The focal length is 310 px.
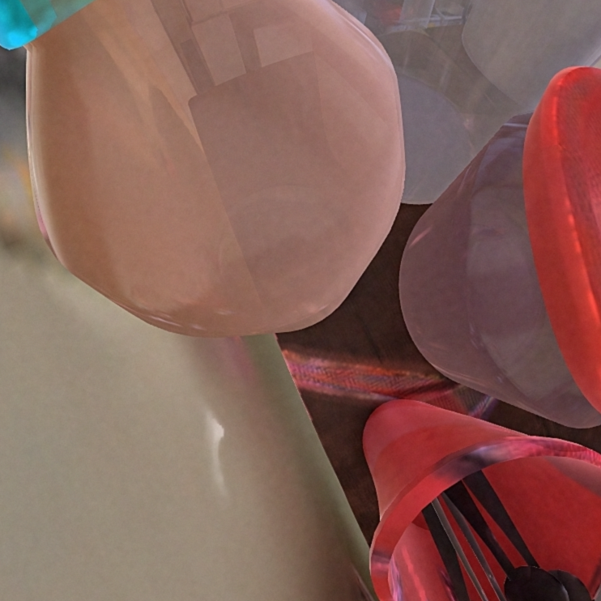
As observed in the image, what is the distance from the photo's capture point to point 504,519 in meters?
0.107

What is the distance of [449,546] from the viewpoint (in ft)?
0.353

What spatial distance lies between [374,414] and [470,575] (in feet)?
0.337

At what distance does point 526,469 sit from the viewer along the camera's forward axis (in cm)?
10.6

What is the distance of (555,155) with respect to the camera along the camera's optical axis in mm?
40

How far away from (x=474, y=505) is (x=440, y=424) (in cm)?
6.8

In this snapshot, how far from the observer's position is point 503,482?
0.419ft

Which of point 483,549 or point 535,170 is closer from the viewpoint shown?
point 535,170

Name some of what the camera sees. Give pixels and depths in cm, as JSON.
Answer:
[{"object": "spoon", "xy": [476, 522], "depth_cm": 10.5}, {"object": "bottle", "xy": [176, 113], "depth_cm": 2.5}]

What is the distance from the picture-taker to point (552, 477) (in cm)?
8.8

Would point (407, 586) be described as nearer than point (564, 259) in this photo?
No

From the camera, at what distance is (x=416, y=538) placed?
0.134 metres

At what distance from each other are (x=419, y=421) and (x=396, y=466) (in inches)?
0.98

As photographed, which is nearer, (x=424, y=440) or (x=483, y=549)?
(x=424, y=440)

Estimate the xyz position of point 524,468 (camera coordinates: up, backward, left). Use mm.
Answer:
(-81, -108, -108)

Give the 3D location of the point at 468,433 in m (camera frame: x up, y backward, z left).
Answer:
(-0.038, -0.074, -0.048)

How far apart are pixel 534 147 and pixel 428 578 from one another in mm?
172

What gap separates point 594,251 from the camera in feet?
0.123
